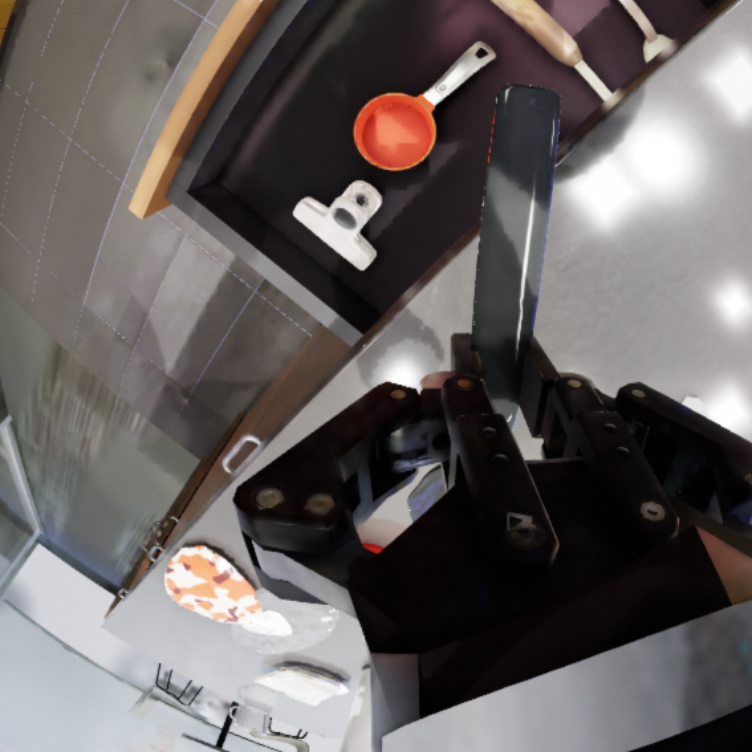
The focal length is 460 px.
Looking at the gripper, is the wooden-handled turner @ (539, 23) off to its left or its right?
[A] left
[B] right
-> [B]
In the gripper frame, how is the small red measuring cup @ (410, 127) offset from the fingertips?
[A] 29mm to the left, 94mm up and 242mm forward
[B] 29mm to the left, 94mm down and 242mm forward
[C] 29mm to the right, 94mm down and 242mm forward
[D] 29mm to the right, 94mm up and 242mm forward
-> [A]
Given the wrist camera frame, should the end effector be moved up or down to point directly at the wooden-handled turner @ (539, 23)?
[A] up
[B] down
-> [A]
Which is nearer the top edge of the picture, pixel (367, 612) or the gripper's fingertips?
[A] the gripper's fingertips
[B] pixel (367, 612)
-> [A]
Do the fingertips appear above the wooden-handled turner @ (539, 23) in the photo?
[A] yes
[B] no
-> [B]
